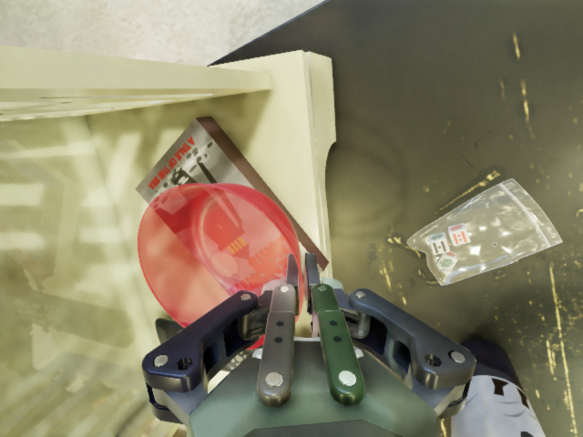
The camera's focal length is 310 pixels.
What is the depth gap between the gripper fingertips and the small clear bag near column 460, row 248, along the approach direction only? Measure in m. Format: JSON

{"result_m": 0.100}

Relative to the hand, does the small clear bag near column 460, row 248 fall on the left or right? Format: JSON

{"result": "right"}

